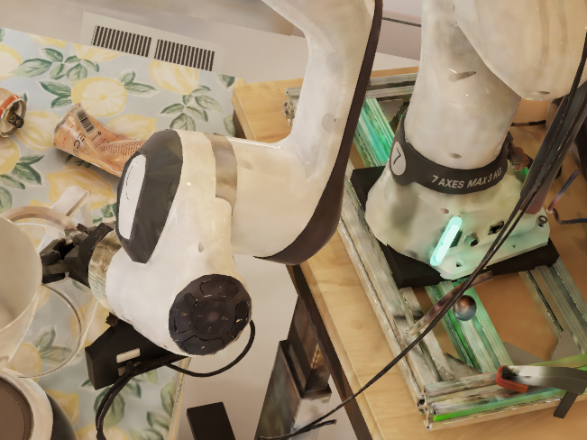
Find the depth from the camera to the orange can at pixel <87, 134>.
1.50 m
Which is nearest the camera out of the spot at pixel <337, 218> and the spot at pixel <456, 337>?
the spot at pixel <337, 218>
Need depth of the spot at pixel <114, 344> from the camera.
1.07 m
